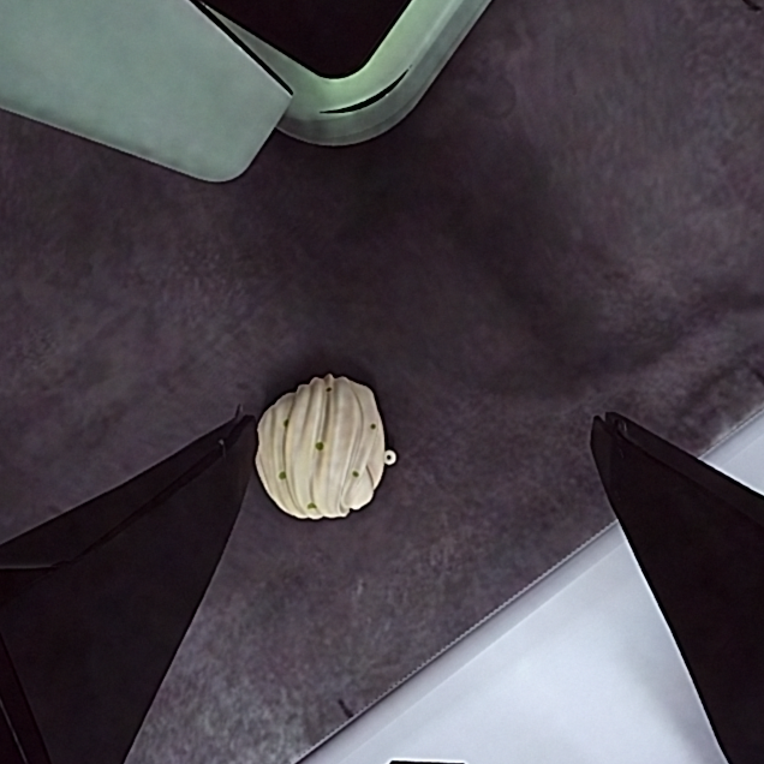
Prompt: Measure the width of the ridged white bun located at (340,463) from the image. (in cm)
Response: 5.3 centimeters

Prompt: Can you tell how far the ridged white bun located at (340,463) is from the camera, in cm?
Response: 19.5 centimeters

